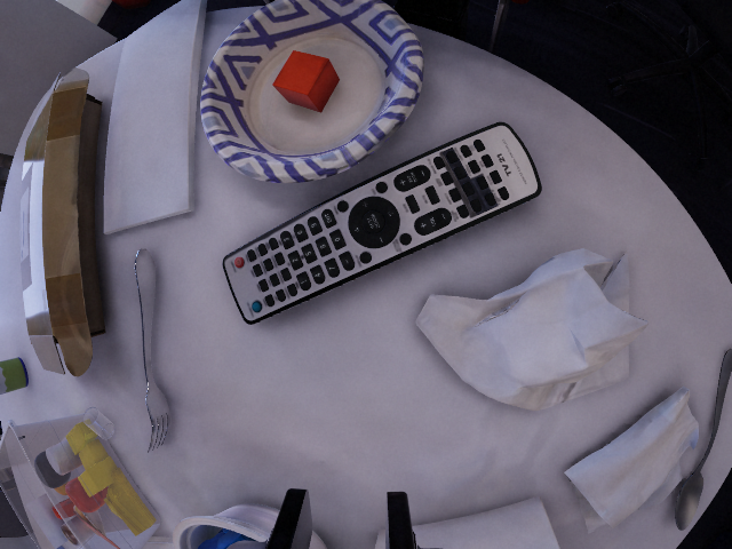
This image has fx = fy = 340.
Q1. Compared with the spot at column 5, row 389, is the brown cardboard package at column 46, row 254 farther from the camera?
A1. Nope.

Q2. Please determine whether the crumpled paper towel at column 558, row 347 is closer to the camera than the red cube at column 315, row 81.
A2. Yep.

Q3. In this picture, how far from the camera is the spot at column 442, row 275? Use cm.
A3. 20.5 cm.

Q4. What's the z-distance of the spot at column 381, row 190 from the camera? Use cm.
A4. 18.7 cm.

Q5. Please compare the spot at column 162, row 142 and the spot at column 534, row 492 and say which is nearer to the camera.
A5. The spot at column 534, row 492.

